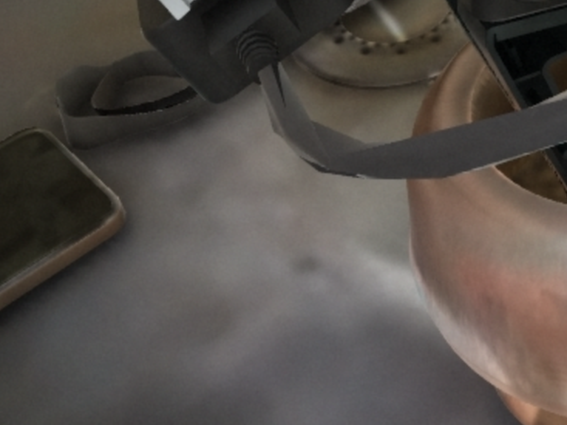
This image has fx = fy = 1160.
Prompt: Answer this for the image: the grey strap at pixel column 81, row 129 closer to the camera than pixel column 529, row 187? Write 1 for yes and 0 for no.
Response: 0

Prompt: depth from camera for pixel column 298, row 306
Give it in centimetres.
Response: 40.6 cm

Prompt: Any idea how far the grey strap at pixel column 81, row 129 is from pixel column 298, row 306 in centimetres?
Response: 13.1 cm

Prompt: If you stretched a string from pixel column 428, row 336 straight to pixel column 212, row 411, how long would it be in centimetres?
Response: 7.5 cm

Prompt: Please determine whether pixel column 212, row 411 is closer to the camera than pixel column 473, row 192. Write 1 for yes and 0 for no.
Response: 0

Prompt: What depth does the camera see pixel column 539, row 351 at in centimetres?
Response: 27.9 cm

Prompt: Measure how far pixel column 302, row 288 and pixel column 529, row 187 are from each other. Give it in centimetres.
Response: 10.7 cm

Prompt: How far does the camera sit from pixel column 302, row 288 in centimetres?
Response: 41.1 cm

